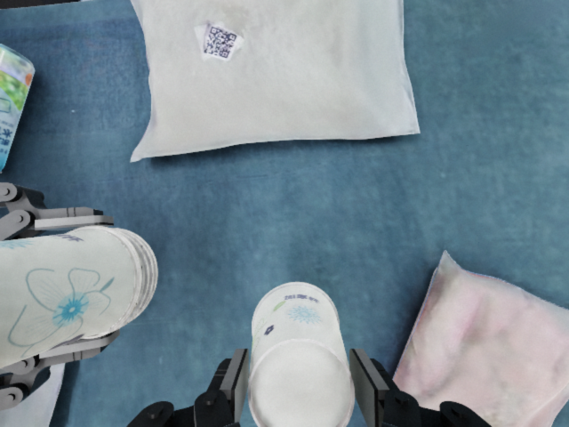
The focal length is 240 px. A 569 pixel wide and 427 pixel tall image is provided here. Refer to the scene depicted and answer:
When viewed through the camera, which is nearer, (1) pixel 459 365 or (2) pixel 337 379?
(2) pixel 337 379

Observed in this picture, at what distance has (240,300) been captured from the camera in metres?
0.295

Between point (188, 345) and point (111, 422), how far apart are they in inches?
5.08

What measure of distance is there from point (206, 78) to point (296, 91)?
0.099 m

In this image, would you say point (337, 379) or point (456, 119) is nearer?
point (337, 379)

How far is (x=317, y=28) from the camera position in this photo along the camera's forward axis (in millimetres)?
272

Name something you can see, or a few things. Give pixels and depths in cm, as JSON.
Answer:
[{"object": "stacked white paper cups", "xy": [308, 385], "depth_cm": 12.1}]

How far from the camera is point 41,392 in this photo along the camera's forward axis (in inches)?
10.66

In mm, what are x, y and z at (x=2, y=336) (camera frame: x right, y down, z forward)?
(-107, 47, 90)

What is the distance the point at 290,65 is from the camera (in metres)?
0.266

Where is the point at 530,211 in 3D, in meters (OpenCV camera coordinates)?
(0.305, -0.003, 0.296)

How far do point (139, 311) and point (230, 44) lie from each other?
0.899ft

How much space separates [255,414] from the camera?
0.384ft

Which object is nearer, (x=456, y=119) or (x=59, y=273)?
(x=59, y=273)

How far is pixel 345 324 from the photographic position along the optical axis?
0.291 m

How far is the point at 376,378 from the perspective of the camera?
10.8 cm

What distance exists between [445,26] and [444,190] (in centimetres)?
21.9

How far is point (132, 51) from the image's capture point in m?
0.319
